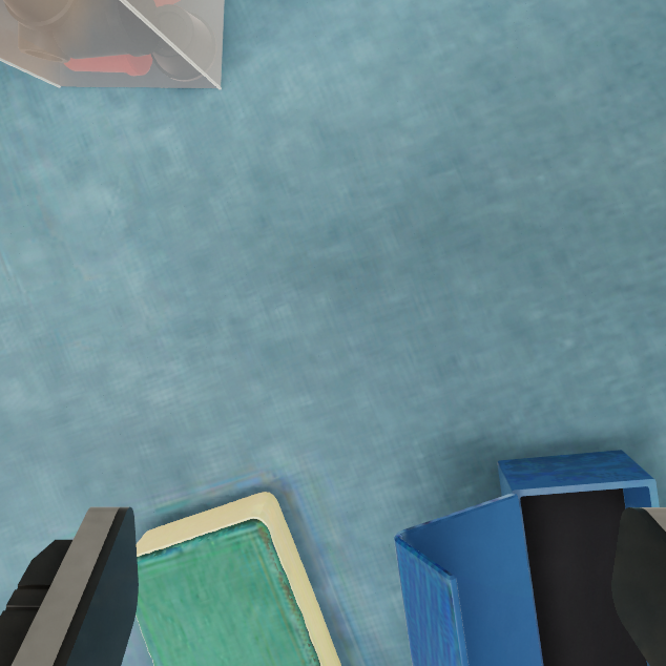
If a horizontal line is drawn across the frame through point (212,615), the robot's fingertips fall above it.
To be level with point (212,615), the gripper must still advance 0.120 m.
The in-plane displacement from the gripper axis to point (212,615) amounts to 0.046 m left and 0.128 m down.
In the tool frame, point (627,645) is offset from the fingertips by 0.127 m right, 0.141 m down and 0.118 m forward.
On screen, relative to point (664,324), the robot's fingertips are lower.
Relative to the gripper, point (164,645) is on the left.
